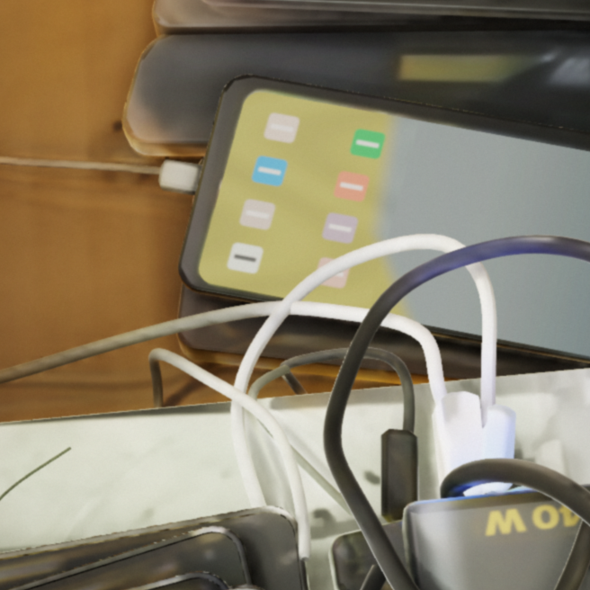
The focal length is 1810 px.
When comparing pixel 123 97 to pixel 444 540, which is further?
pixel 123 97

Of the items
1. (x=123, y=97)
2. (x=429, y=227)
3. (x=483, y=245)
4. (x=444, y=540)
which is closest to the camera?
(x=444, y=540)

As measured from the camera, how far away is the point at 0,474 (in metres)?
0.485

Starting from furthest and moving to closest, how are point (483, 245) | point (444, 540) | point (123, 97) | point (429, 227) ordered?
point (123, 97) > point (429, 227) > point (483, 245) > point (444, 540)

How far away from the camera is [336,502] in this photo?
18.76 inches

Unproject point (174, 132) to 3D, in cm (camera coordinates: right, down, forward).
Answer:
(-4.5, -6.0, 67.4)

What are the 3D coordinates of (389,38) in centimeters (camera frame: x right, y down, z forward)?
(3.5, -9.6, 67.5)

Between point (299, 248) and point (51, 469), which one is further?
point (299, 248)

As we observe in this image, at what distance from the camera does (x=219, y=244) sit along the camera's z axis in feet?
2.112

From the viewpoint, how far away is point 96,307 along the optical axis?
67.6 cm

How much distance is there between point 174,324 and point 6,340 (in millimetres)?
164

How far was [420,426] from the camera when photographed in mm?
482

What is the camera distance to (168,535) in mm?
434

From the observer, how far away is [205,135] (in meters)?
0.673

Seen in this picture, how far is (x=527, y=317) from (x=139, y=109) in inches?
6.52

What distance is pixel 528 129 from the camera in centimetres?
64.4

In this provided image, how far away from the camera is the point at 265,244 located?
0.642m

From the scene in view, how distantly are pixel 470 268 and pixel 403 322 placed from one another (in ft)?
0.075

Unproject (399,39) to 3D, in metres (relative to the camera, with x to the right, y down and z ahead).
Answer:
(0.039, -0.096, 0.675)

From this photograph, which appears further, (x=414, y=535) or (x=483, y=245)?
(x=483, y=245)

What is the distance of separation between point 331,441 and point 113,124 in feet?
0.940

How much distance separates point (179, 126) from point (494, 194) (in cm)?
12.2

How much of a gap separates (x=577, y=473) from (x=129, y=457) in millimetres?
120
